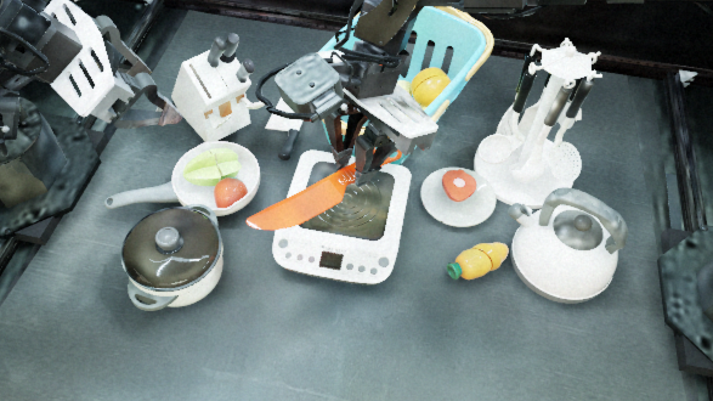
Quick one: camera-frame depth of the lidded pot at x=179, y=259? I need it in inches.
25.8
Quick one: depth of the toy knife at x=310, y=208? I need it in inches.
25.0
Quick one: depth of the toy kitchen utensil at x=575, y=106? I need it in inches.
28.1
